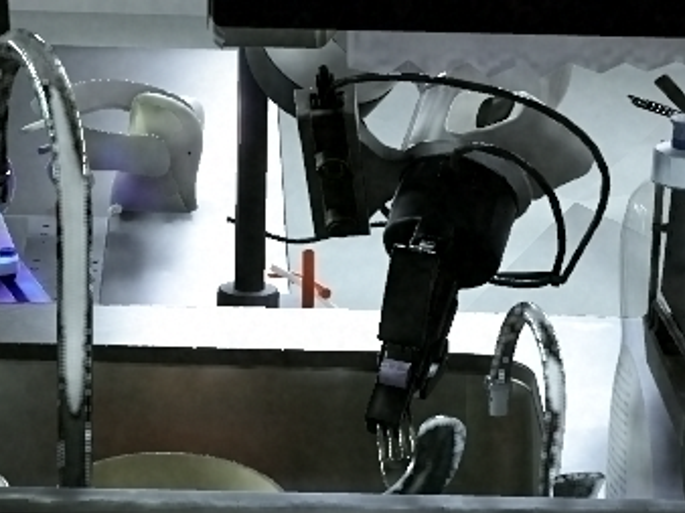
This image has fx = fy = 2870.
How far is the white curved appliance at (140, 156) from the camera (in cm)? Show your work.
Real size ≈ 11.5 cm
Edge pixels: (137, 83), (143, 210)
Apparent size = √((143 − 137)² + (210 − 83)²) = 127 px
Distance = focal length × real size / apparent size = 2870 × 11.5 / 127 = 259.9 cm
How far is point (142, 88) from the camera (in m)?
2.58
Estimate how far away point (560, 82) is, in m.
1.81
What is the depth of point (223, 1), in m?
1.28
